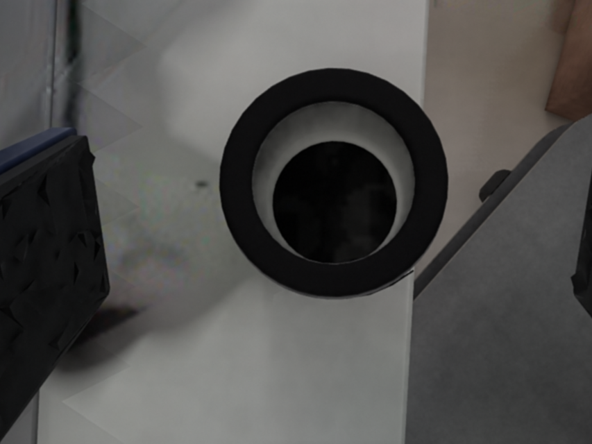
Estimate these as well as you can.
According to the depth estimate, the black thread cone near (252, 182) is 0.075m from the camera.
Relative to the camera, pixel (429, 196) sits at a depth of 0.073m.
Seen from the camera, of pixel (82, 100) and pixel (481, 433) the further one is pixel (481, 433).
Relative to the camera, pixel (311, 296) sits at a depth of 0.082m.
